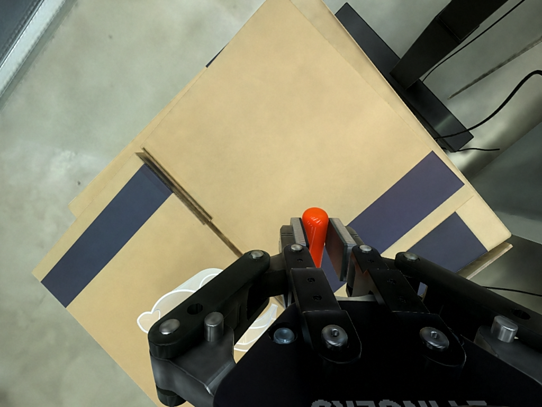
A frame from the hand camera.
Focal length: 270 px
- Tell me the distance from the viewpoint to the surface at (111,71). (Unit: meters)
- Estimated at 1.076 m.
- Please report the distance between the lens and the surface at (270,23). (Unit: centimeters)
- It's 29.7 cm away.
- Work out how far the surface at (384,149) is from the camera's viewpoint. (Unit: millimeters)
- 302 mm from the camera.
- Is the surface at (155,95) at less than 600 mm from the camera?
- No.
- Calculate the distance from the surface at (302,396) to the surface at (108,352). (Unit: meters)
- 0.433 m or so.
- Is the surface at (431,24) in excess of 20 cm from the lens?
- Yes.
